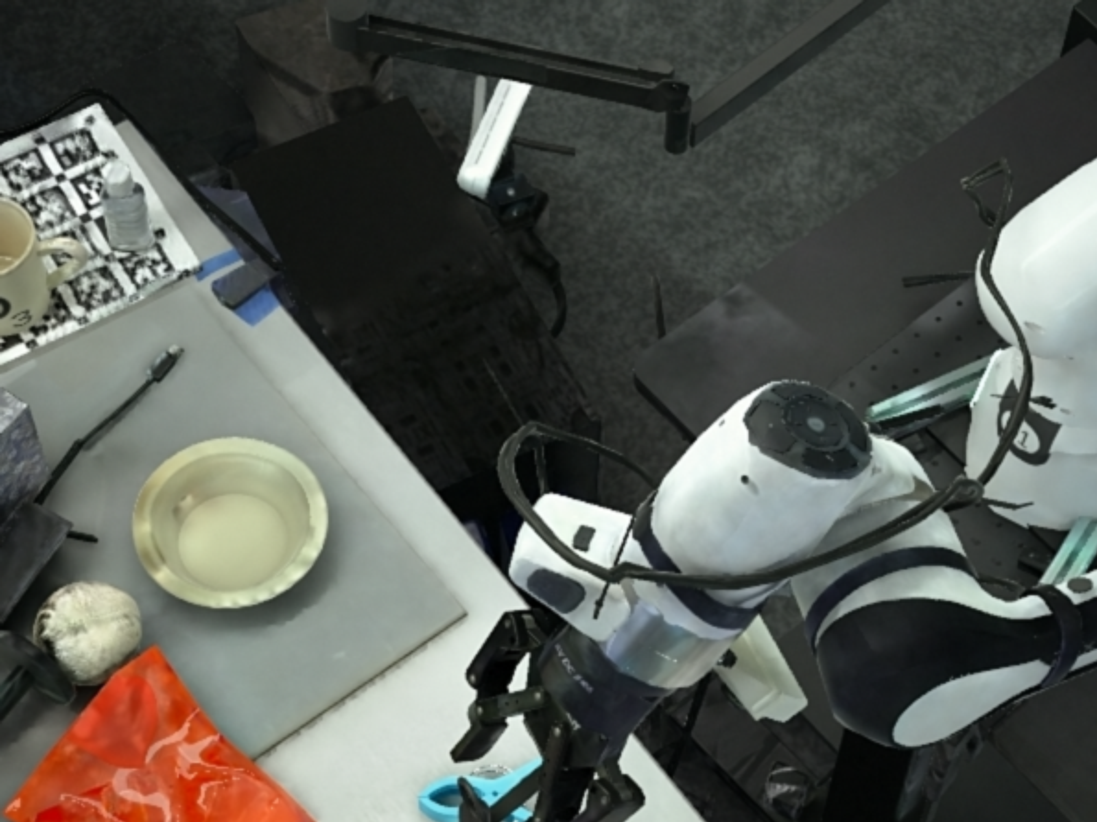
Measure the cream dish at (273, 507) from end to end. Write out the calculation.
Physical size ≈ 15.7 cm
Edges: (132, 522), (327, 522)
Size in pixels = 327 − 132 = 195 px
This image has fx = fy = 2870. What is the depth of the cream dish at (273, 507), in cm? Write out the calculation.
Distance from the camera = focal length × physical size / size in pixels = 2870 × 15.7 / 195 = 231.1 cm
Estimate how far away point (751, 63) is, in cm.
210.1
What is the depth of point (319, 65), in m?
3.285
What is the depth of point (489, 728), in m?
1.693
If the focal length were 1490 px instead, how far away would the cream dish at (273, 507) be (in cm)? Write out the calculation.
Distance from the camera = focal length × physical size / size in pixels = 1490 × 15.7 / 195 = 120.0 cm
